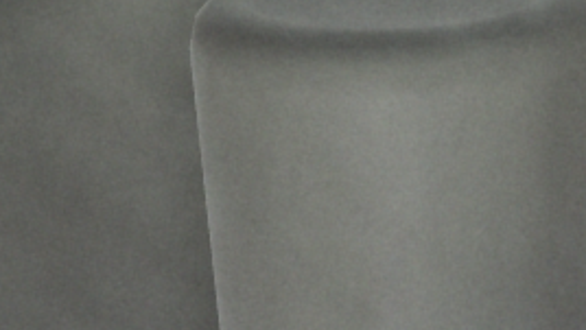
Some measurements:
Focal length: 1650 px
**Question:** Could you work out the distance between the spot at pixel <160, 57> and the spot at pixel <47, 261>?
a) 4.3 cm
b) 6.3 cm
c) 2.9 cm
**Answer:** c

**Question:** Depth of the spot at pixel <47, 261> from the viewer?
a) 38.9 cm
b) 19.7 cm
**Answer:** b

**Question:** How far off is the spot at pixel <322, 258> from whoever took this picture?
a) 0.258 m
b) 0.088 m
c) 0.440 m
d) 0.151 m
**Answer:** d

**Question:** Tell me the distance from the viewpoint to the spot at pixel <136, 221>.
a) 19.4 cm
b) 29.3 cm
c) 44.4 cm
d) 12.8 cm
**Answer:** a

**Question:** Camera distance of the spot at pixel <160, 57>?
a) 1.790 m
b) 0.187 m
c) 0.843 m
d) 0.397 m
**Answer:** b

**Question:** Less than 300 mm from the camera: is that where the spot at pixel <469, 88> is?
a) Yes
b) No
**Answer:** a

